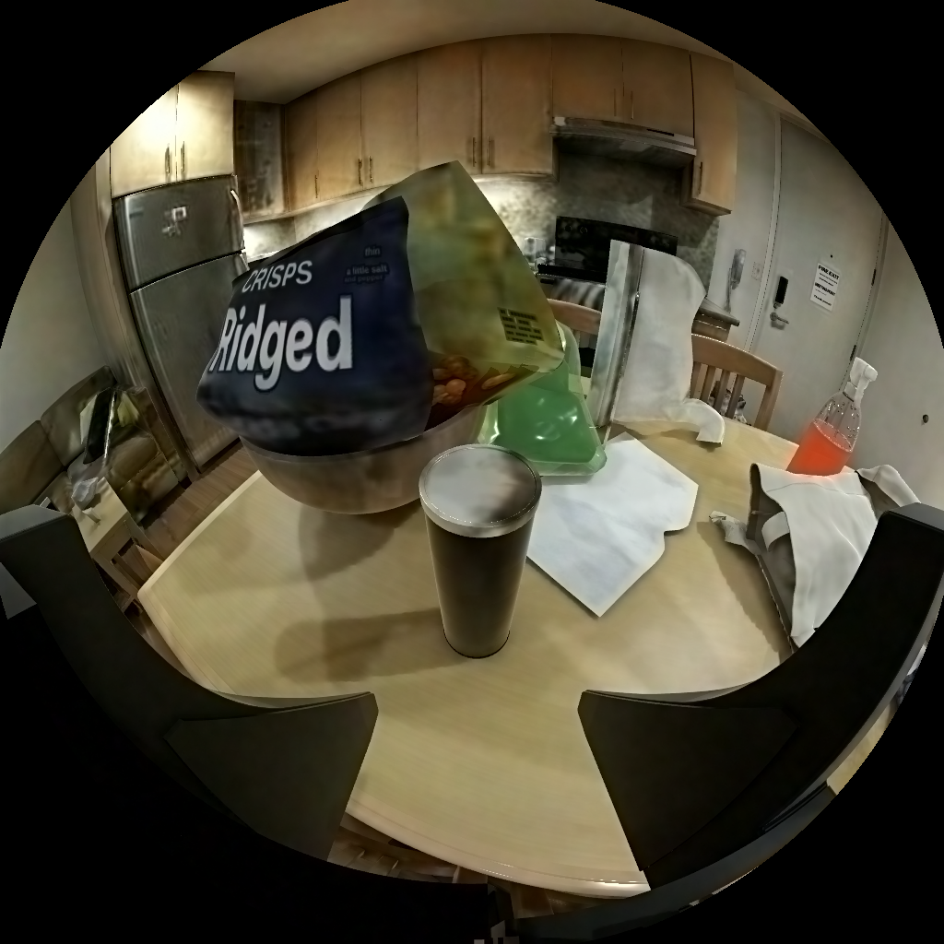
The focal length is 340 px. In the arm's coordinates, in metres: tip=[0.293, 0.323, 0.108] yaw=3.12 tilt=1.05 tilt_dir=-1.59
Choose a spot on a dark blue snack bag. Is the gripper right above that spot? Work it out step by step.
Dark blue snack bag: at (348, 383)
Where the gripper would land: (475, 736)
Gap right in the picture ≈ -0.073 m
Gap up in the picture ≈ 0.144 m
Picture right, in the arm's axes = (cos(yaw), sin(yaw)) = (cos(3.12), sin(3.12)) = (-1.000, 0.022)
Picture up, in the arm's axes = (-sin(yaw), cos(yaw)) = (-0.022, -1.000)
Move = gap right × picture right + gap up × picture up = -0.073 × (-1.000, 0.022) + 0.144 × (-0.022, -1.000) = (0.070, -0.146) m
Goal = tip + move = (0.293, 0.323) + (0.070, -0.146) = (0.363, 0.177) m
Distance to move = √(0.070² + (-0.146)²) = 0.162 m
Lined up (within 0.02 m)? 0.162 ≥ 0.02, so no
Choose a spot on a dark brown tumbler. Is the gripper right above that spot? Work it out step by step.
Dark brown tumbler: at (469, 604)
Where the gripper would land: (475, 736)
Gap right in the picture ≈ -0.004 m
Gap up in the picture ≈ 0.066 m
Picture right, in the arm's axes = (cos(yaw), sin(yaw)) = (cos(3.12), sin(3.12)) = (-1.000, 0.022)
Picture up, in the arm's axes = (-sin(yaw), cos(yaw)) = (-0.022, -1.000)
Move = gap right × picture right + gap up × picture up = -0.004 × (-1.000, 0.022) + 0.066 × (-0.022, -1.000) = (0.003, -0.066) m
Goal = tip + move = (0.293, 0.323) + (0.003, -0.066) = (0.296, 0.257) m
Distance to move = √(0.003² + (-0.066)²) = 0.066 m
Lined up (within 0.02 m)? 0.066 ≥ 0.02, so no
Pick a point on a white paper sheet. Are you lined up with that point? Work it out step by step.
White paper sheet: at (603, 556)
Where the gripper would land: (475, 736)
Gap right in the picture ≈ 0.129 m
Gap up in the picture ≈ 0.162 m
Picture right, in the arm's axes = (cos(yaw), sin(yaw)) = (cos(3.12), sin(3.12)) = (-1.000, 0.022)
Picture up, in the arm's axes = (-sin(yaw), cos(yaw)) = (-0.022, -1.000)
Move = gap right × picture right + gap up × picture up = 0.129 × (-1.000, 0.022) + 0.162 × (-0.022, -1.000) = (-0.133, -0.159) m
Goal = tip + move = (0.293, 0.323) + (-0.133, -0.159) = (0.160, 0.164) m
Distance to move = √((-0.133)² + (-0.159)²) = 0.207 m
Lined up (within 0.02 m)? 0.207 ≥ 0.02, so no
